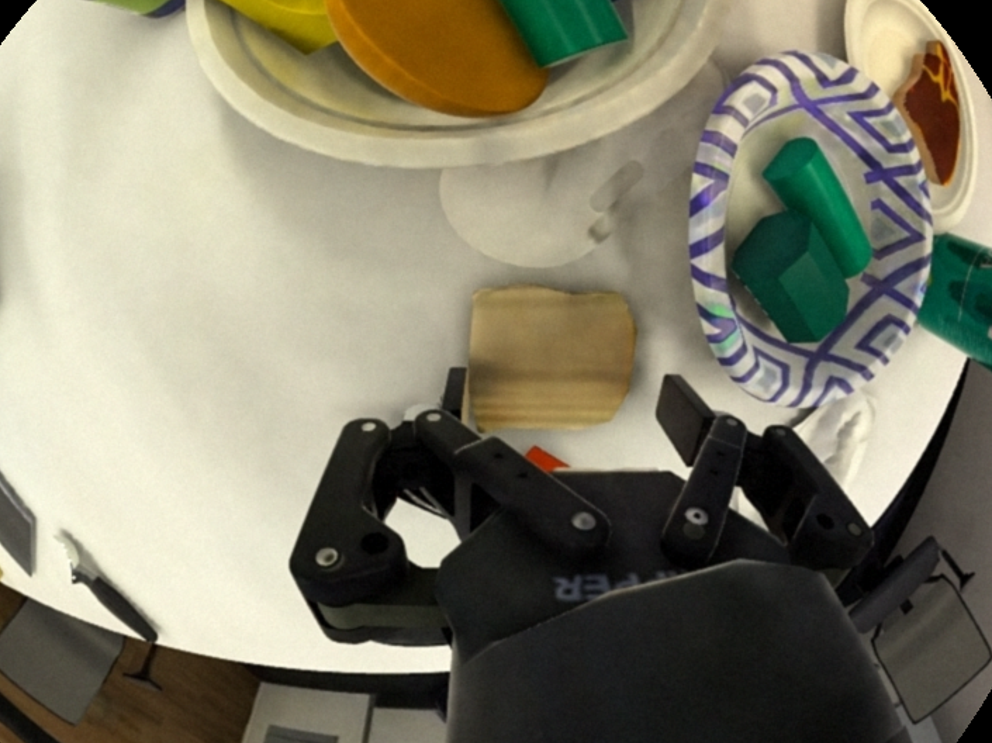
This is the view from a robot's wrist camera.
shift to point the gripper at the point at (930, 339) - 0.275 m right, 0.036 m up
range to the point at (930, 339) - 0.153 m
